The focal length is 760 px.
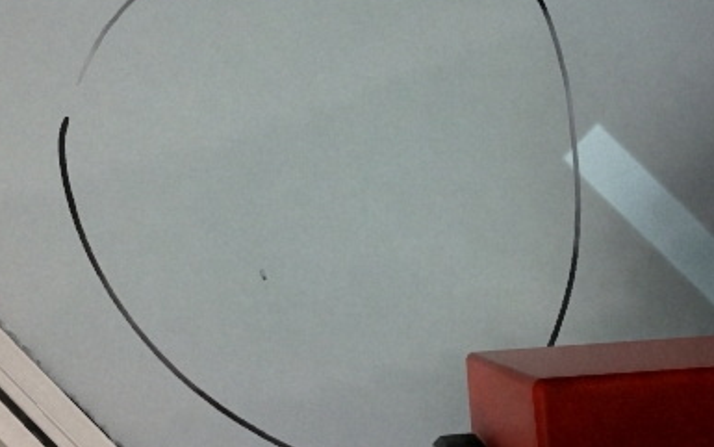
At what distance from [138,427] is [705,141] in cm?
14.6

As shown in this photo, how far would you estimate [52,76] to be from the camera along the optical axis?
7.06 inches

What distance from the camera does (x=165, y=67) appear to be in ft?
0.589

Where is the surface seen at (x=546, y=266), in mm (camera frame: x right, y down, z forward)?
(43, 10, 174)

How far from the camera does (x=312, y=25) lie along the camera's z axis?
18.0 cm

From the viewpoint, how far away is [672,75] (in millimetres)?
178

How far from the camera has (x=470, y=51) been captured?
0.179m

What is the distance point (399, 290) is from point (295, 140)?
43mm

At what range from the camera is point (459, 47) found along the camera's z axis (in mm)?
179

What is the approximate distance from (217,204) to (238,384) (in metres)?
0.041

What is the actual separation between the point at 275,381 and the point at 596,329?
74mm

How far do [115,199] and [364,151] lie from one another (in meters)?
0.059

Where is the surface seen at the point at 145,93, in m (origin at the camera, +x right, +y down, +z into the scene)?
(-0.050, -0.031, 0.179)

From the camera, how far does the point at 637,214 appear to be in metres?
0.175

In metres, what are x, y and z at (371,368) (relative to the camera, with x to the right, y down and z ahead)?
(0.003, 0.033, 0.173)

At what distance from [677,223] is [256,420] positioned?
0.349ft

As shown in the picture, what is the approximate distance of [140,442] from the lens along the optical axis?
6.83 inches

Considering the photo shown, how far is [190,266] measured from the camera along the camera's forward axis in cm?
17.6
